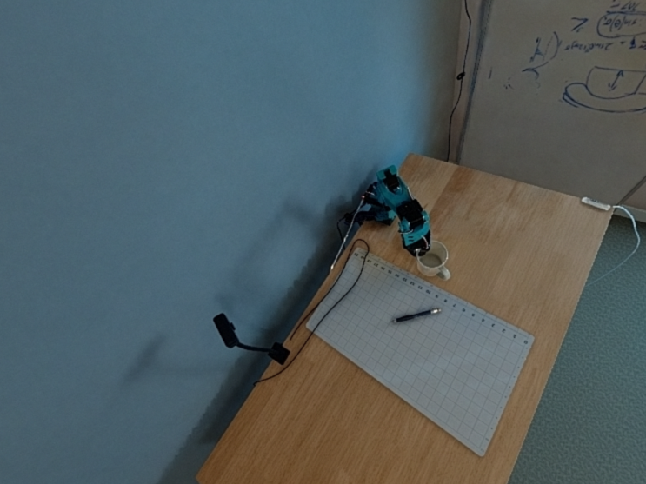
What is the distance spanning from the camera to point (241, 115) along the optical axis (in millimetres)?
570

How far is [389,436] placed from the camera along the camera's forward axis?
653 millimetres

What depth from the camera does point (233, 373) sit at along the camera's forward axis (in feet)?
2.972

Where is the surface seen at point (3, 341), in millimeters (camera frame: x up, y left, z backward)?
(-144, 464, -429)

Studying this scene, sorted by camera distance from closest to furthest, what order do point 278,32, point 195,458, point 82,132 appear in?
point 82,132 → point 278,32 → point 195,458

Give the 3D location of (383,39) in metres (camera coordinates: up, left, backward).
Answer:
(0.616, -0.188, -0.822)

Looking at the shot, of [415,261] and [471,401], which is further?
[415,261]

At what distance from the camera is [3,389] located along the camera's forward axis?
1.490 feet

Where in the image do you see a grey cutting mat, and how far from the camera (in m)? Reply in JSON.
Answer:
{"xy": [456, 385], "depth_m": 0.648}

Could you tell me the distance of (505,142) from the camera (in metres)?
1.470

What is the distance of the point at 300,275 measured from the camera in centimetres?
98.6

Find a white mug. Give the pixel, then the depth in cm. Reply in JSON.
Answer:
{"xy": [439, 251], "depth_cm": 74.0}

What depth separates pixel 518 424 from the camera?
22.80 inches

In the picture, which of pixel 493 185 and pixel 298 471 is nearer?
pixel 298 471

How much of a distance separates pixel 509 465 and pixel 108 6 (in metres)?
1.049

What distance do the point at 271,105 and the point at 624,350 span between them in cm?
183.8

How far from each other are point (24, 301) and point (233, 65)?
1.654 ft

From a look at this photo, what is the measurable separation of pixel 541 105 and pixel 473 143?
15.83 inches

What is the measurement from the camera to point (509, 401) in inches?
23.69
